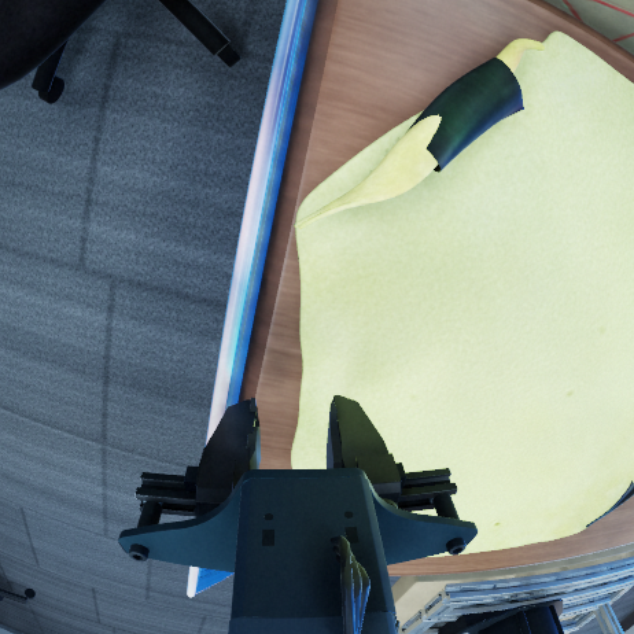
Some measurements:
How far is the yellow cloth seen at (550, 295) from where the picture was taken, in cm? -> 17.5
What's the depth of point (202, 250) in this frame, in cm? -> 81.7
Check: point (143, 269) nearer than 60 centimeters to camera? -> Nope.
Check whether point (109, 2) lies at a greater depth than point (550, 397). -> Yep.
How far from the camera would you say point (277, 581) is, in cm? -> 6.7
I need to know: is point (8, 316) nearer the camera than point (154, 36) is? -> Nope.
